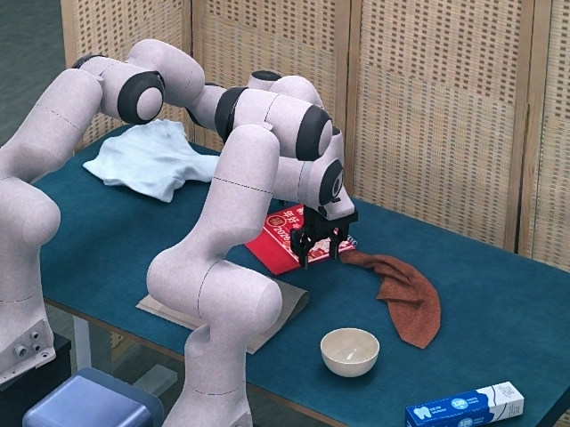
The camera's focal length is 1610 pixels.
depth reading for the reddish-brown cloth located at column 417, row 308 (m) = 3.39
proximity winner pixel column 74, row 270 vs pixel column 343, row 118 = pixel column 74, row 270
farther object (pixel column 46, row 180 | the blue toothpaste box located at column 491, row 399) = pixel column 46, row 180
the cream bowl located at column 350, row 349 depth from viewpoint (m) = 3.26
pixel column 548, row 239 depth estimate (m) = 3.88
